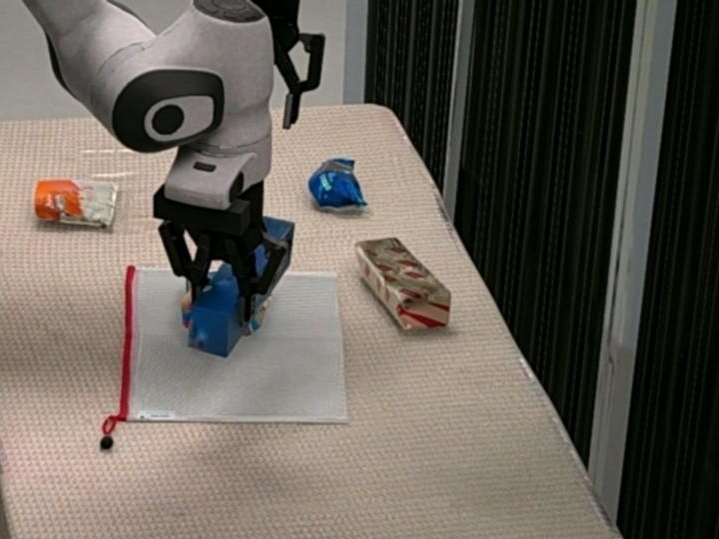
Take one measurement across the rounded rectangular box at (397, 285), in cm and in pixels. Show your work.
Actual size ≈ 5.9 cm
Endpoints: (381, 299), (423, 265)
Apparent size = √((423 − 381)² + (299 − 265)²) = 54 px
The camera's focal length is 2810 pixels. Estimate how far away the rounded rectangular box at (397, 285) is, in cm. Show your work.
Distance from the camera = focal length × actual size / apparent size = 2810 × 5.9 / 54 = 307.0 cm
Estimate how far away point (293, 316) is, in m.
3.073
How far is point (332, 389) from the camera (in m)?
2.938
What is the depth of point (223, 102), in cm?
263.6
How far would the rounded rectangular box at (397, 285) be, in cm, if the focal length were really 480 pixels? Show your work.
Distance from the camera = focal length × actual size / apparent size = 480 × 5.9 / 54 = 52.4 cm
